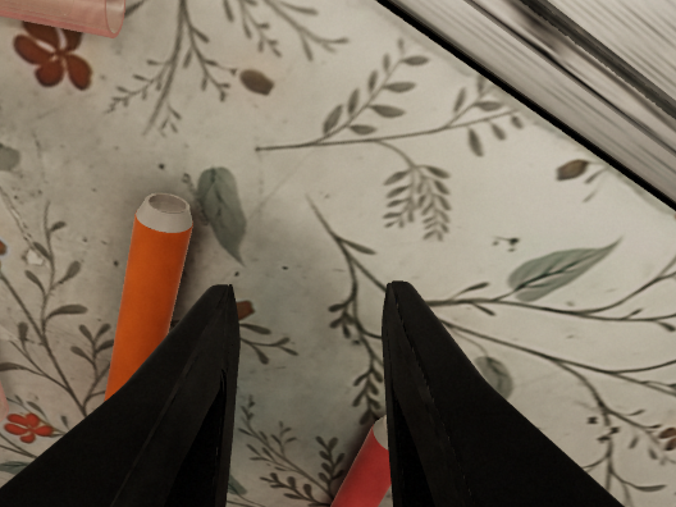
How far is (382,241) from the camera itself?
15.9 centimetres

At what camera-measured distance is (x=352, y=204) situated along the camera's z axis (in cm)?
15.2

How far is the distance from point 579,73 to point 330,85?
0.066m

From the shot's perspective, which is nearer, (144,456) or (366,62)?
(144,456)

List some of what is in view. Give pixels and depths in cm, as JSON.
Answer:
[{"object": "red pen", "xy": [361, 492], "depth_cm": 19.1}]

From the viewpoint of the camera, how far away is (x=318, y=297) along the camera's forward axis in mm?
168

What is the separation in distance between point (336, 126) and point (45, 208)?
8.4 centimetres

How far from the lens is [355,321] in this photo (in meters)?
0.173

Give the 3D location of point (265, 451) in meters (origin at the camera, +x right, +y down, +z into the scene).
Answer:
(-0.027, 0.072, 0.201)

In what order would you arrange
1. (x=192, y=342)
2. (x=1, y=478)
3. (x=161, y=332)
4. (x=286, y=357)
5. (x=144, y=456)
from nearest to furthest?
(x=144, y=456) < (x=192, y=342) < (x=161, y=332) < (x=286, y=357) < (x=1, y=478)

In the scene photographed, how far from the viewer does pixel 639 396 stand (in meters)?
0.194

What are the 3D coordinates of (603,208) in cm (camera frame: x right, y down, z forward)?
(7.5, -1.3, 15.6)

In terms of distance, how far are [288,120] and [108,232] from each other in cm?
6.2

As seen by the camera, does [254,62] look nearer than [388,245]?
Yes

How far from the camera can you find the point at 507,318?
0.175m

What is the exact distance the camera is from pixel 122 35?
5.02 inches

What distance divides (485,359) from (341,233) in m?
0.068

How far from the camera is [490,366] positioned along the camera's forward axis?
7.26 inches
